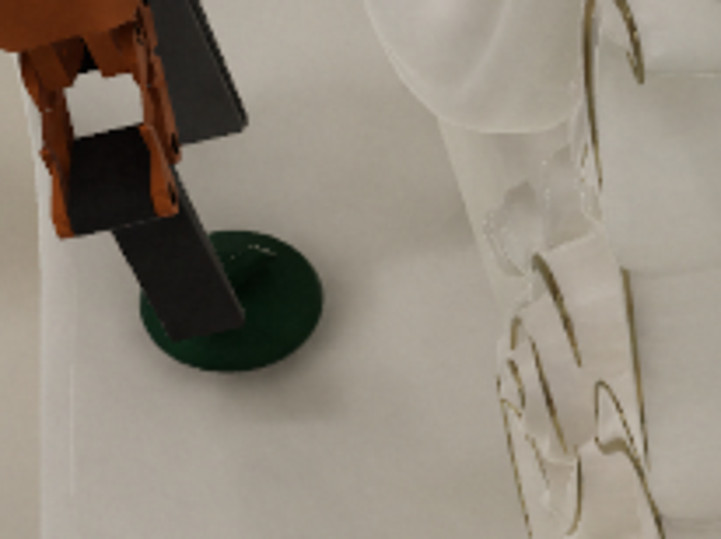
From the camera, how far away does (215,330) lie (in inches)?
33.44

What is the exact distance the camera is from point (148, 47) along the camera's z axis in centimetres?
79.3

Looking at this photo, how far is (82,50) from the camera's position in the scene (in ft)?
2.64

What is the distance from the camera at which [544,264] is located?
72.7cm

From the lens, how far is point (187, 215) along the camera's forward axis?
0.81 metres
